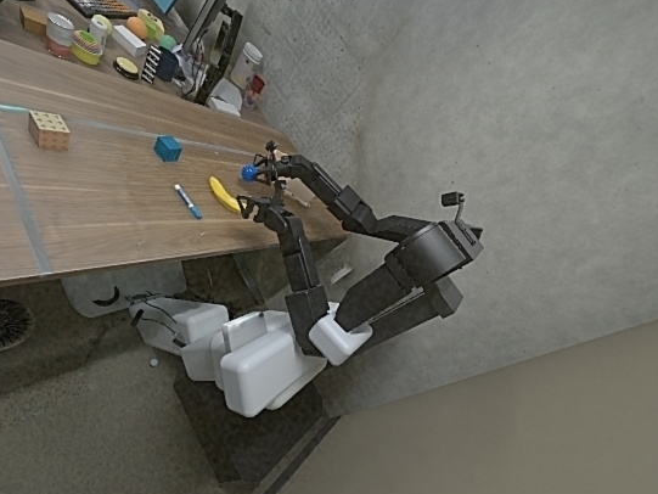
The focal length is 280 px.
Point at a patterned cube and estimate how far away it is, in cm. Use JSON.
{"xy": [55, 136], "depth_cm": 65.7}
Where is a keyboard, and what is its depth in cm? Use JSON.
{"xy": [88, 9], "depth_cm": 112.8}
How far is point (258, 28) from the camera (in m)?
1.651
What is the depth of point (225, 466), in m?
1.187
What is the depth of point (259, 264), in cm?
201.0
